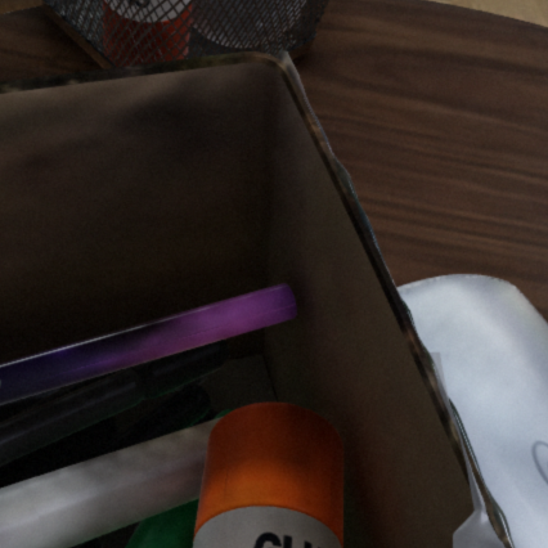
What depth does the camera see the mesh pen holder located at (66,9) at? No need to be exact.
Answer: About 35 cm.
How far is the mesh pen holder located at (66,9) from pixel (251,216)? No need to be exact.
Answer: Looks like 14 cm.
If I'm looking through this camera, how far away is pixel (251,216)? No need to be exact.
Answer: 24 cm from the camera.
